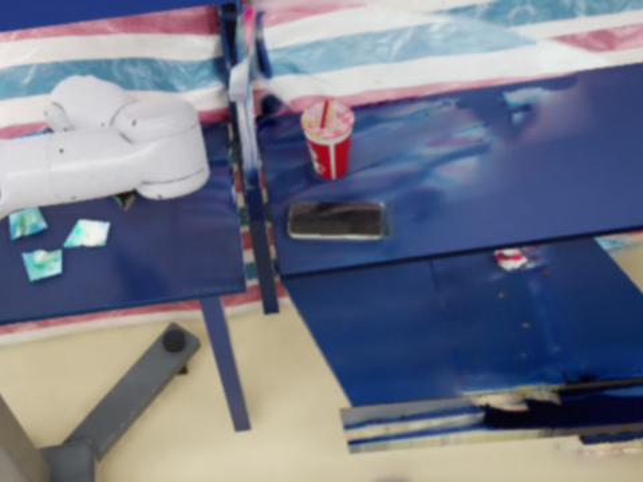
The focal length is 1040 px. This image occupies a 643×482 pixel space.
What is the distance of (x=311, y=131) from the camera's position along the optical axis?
1846 millimetres

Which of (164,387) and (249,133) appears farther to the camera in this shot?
(164,387)

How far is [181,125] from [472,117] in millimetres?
855

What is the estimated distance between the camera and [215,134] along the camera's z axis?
202.9 cm

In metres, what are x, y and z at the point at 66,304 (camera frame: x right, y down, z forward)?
(-0.449, 0.112, 1.824)

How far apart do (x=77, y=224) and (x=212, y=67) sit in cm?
38.5

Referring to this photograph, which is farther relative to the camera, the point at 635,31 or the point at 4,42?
the point at 635,31

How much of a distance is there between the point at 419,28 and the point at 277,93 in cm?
29.5

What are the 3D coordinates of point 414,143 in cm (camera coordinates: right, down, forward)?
(17.7, -18.5, 199.5)

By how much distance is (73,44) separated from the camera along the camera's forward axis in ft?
6.27

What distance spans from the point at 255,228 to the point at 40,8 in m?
1.40

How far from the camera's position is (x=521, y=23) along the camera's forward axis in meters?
2.00

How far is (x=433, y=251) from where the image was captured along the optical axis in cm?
185.6

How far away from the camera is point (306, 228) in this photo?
1.89 metres

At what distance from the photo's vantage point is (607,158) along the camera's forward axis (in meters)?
1.95

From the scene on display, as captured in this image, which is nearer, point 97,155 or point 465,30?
point 97,155

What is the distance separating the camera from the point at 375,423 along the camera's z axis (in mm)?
2180
